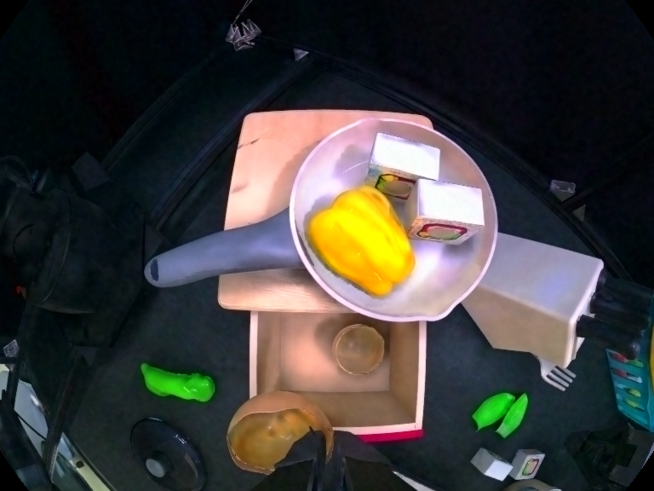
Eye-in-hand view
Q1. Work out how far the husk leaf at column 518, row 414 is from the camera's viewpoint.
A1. It's about 21.3 centimetres away.

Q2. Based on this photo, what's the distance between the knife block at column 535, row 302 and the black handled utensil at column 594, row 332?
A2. My estimate is 5.4 centimetres.

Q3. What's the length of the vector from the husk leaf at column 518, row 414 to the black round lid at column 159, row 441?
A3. About 42.0 centimetres.

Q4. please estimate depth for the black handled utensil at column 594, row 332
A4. I'd estimate 10.3 centimetres.

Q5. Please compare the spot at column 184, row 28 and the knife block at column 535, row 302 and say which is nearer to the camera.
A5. The knife block at column 535, row 302 sits closer.

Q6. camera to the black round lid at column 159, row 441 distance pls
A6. Close to 20.3 centimetres.

